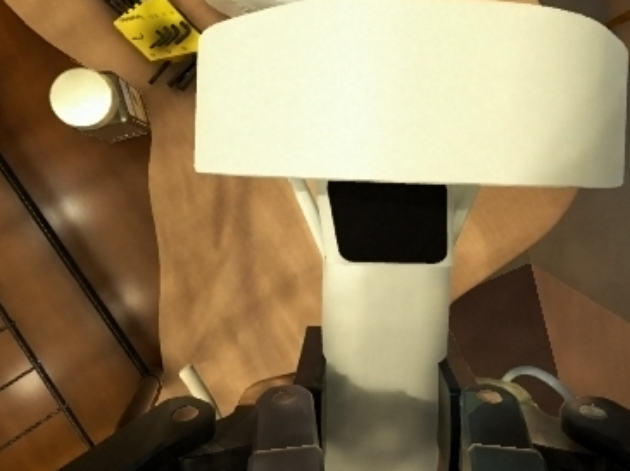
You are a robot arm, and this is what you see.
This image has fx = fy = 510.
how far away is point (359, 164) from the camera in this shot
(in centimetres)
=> I'd say 7.1 cm.
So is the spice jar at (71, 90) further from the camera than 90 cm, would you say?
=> No
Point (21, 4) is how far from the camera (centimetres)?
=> Somewhere near 45.8 cm.
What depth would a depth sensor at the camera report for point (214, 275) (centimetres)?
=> Somewhere near 48.0 cm.
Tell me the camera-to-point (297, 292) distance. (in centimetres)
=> It's 49.6 cm away.
